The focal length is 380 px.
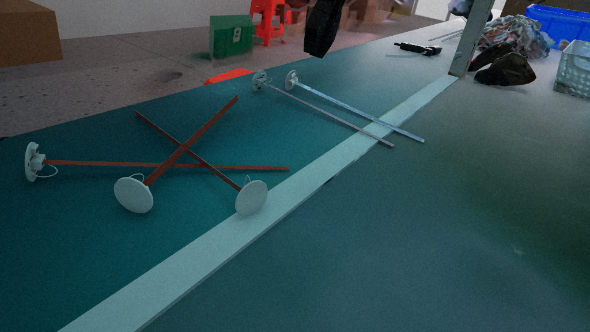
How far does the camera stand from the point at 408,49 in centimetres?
124.5

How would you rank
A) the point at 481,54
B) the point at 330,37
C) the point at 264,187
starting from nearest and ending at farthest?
the point at 264,187
the point at 330,37
the point at 481,54

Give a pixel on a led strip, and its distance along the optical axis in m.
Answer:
(291, 81), 0.744 m

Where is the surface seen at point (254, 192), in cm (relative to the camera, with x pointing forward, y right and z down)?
(39.2, -4.2, 2.7)

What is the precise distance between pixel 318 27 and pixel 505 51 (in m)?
0.67

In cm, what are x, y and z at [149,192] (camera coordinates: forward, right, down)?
(36.5, -14.1, 2.5)

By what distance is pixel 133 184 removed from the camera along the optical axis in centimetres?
36.3

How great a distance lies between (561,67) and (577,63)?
0.04 m

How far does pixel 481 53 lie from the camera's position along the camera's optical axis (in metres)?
1.04

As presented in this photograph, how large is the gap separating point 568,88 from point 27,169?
1254 millimetres

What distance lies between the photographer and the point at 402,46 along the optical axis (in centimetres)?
125.1

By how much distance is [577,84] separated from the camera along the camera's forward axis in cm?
103.4

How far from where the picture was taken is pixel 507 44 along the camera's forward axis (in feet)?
3.32

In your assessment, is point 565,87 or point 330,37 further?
point 565,87

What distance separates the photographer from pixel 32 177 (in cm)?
39.6

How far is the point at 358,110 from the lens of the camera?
69.6 cm

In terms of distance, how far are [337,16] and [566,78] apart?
0.74 m

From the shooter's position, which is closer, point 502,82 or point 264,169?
point 264,169
